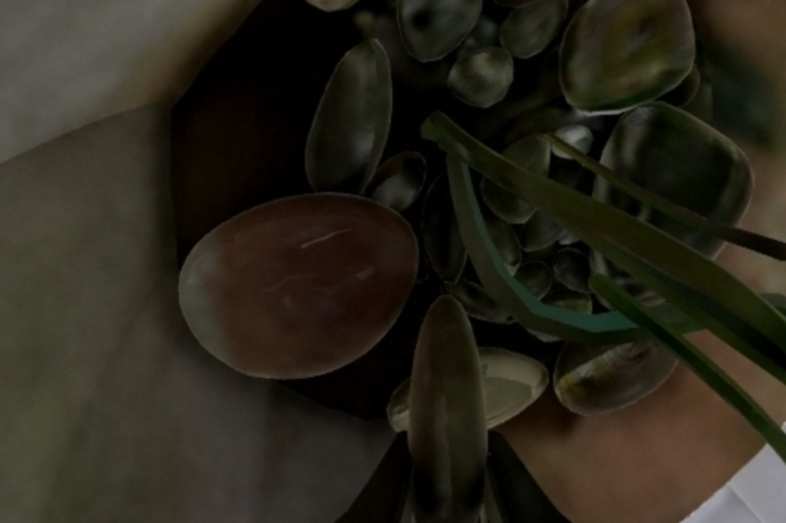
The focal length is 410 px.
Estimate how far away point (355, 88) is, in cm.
6.8
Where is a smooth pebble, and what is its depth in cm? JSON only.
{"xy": [303, 315], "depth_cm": 8.4}
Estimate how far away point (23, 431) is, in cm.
3.0
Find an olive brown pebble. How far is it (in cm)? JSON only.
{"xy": [440, 435], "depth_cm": 6.9}
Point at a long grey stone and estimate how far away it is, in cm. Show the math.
Location: (349, 158)
Edge pixels: (317, 106), (389, 130)
Size in the image = sqrt((389 - 317)**2 + (130 - 106)**2) = 76 px
True size ~ 1.5 cm
Depth = focal length * true size / size in the image = 410 * 1.5 / 76 = 8.1 cm
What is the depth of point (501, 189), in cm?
9.4
